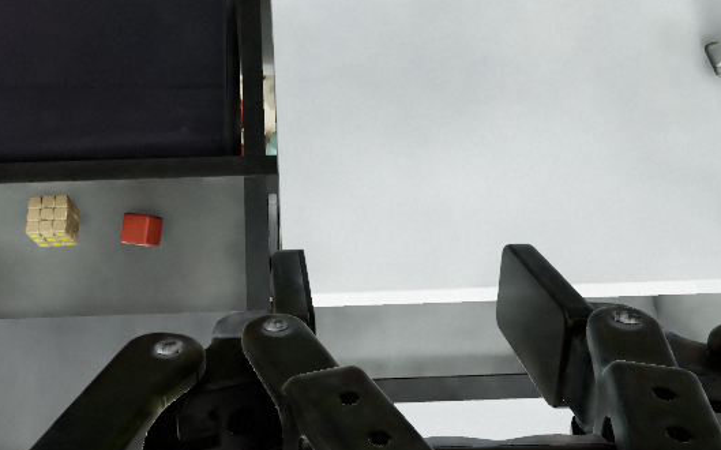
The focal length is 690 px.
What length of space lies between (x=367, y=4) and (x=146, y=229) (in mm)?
333

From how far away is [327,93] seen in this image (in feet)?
0.814

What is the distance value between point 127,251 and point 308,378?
572mm

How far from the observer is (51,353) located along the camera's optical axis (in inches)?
31.40

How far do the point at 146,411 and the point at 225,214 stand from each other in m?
0.479

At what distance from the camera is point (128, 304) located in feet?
2.588

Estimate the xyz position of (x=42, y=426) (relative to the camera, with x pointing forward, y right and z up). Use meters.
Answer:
(0.766, -0.373, -0.236)

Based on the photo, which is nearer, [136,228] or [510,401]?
[510,401]

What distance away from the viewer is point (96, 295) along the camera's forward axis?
2.443 feet

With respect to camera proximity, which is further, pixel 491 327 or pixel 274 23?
pixel 491 327

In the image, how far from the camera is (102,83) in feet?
1.741

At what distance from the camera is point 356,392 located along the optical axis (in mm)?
93

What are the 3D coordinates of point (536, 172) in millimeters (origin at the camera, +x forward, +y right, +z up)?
(245, 59, 18)

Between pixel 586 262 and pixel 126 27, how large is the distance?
1.481 feet

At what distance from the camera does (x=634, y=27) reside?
0.898 ft

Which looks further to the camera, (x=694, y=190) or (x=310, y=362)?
(x=694, y=190)

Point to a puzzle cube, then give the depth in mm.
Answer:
[47, 224], 492 mm

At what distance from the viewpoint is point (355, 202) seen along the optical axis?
233 mm
